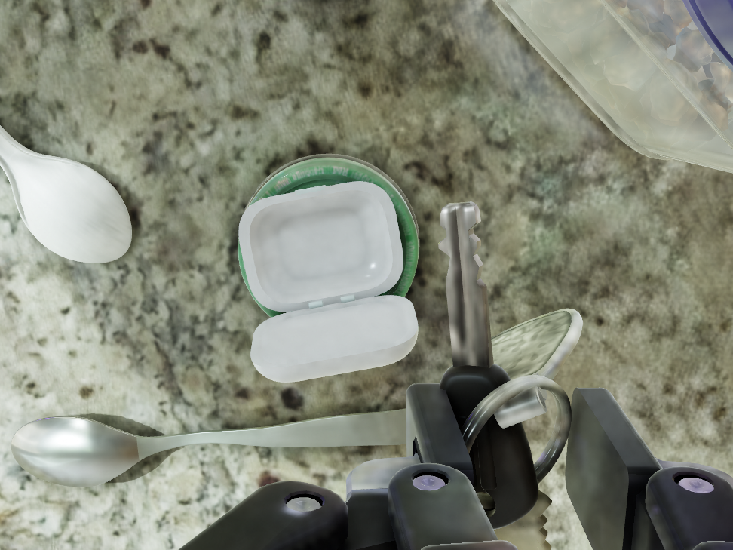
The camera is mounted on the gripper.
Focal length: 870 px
- Let me know the depth of the metal spoon seen at (91, 447). (in millimeters) Answer in JSON.
- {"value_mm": 356}
- Say the depth of the small white case seen at (323, 238). (in millimeters) Answer in JSON.
- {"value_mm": 337}
- Let me know the depth of the small keys seen at (504, 480). (in millimeters) Answer in JSON.
- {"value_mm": 159}
- How far does the camera sit from point (391, 268), in millimeters? Answer in JSON.
- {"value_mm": 332}
